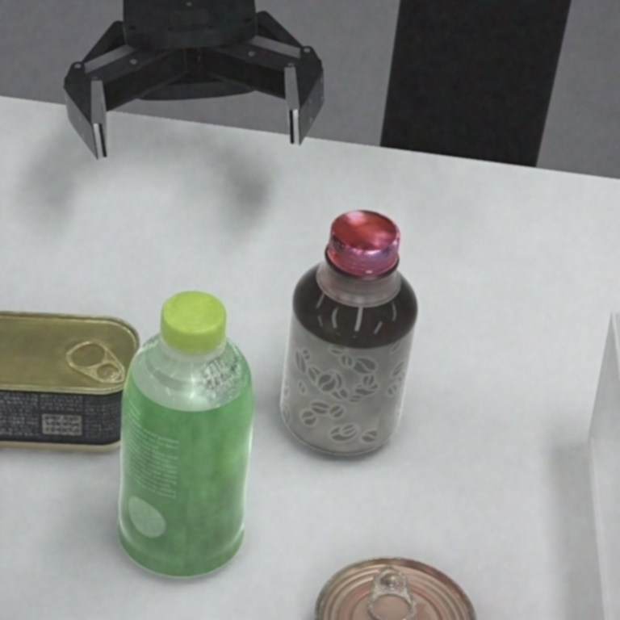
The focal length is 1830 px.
Question: Which is the far one, the spot at 186,8 or the dark bottle at 349,343?
Answer: spot at 186,8

Question: dist the green bottle at 174,423 to the spot at 180,240 in cm? Just the number.
Answer: 29

Question: How far into the scene is the spot at 92,345, counting from the camera in cm? Just the number.
Answer: 96

